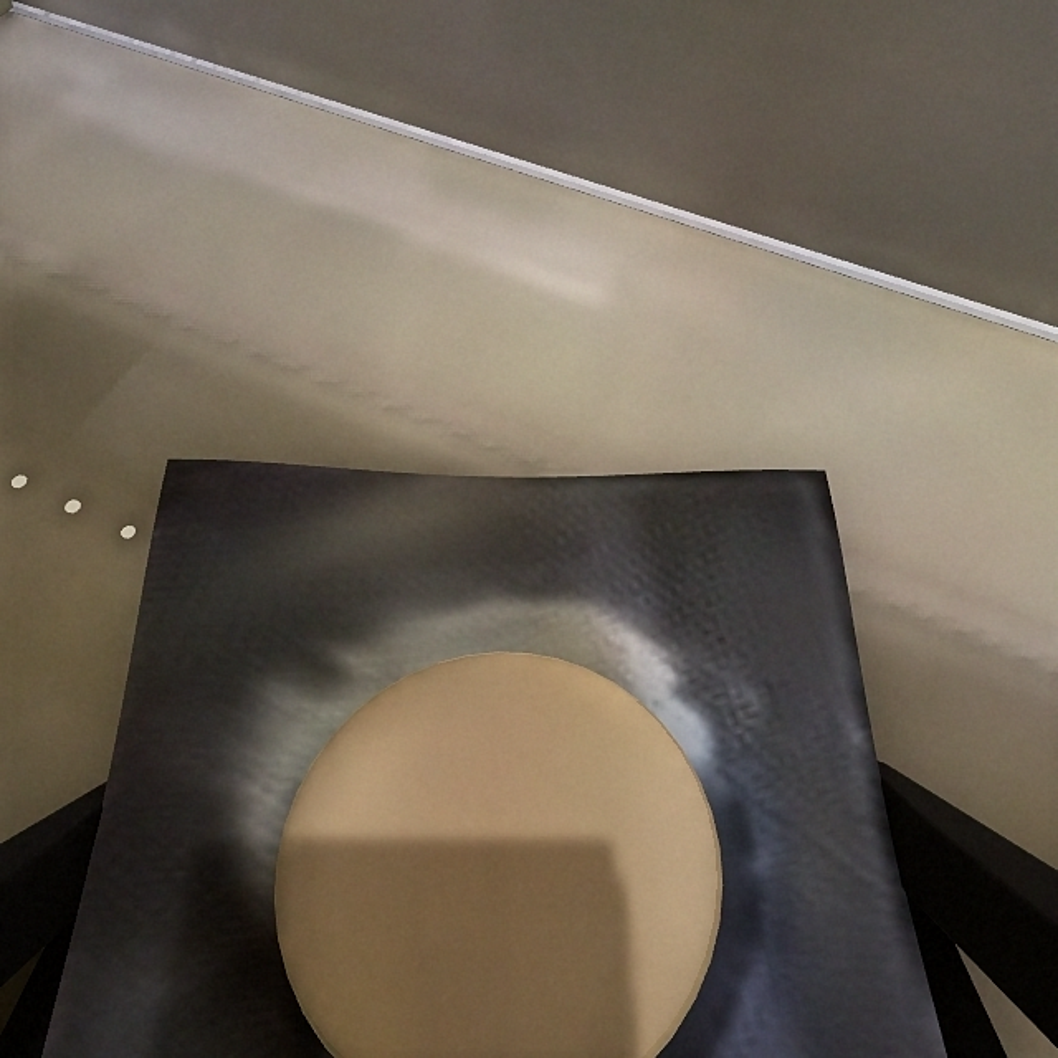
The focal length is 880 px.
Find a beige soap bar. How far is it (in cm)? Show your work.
Position in the image: (424, 896)
Opposite edges: (277, 854), (720, 854)
Apparent span = 720 − 277 = 443 px
Real span ≈ 4.7 cm
Distance from the camera = focal length × real span / apparent span = 880 × 4.7 / 443 = 9.3 cm
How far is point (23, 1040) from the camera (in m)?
0.091
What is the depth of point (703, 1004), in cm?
9.3
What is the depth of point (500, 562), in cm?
11.8
